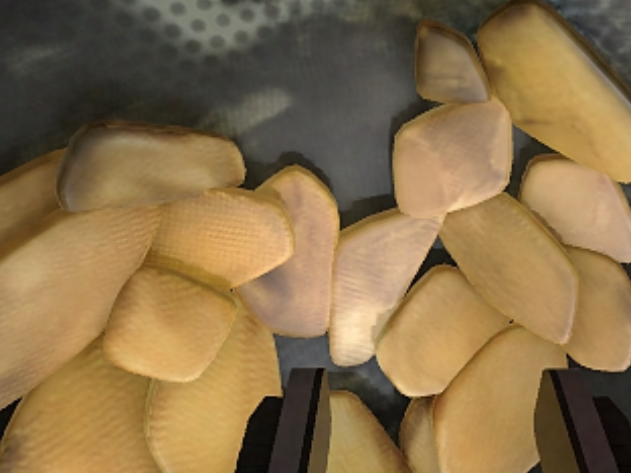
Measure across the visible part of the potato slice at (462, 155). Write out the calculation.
Physical size ≈ 3.7 cm
Endpoints: (392, 168), (511, 147)
Size in pixels = √((511 - 392)² + (168 - 147)²) = 121 px
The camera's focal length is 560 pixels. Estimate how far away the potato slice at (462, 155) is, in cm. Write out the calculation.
Distance from the camera = focal length · physical size / size in pixels = 560 · 3.7 / 121 = 17.1 cm
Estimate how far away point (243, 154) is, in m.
0.17
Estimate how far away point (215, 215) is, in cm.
16.6
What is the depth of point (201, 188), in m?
0.16
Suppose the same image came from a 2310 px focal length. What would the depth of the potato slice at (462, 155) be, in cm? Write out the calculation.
Distance from the camera = focal length · physical size / size in pixels = 2310 · 3.7 / 121 = 70.6 cm
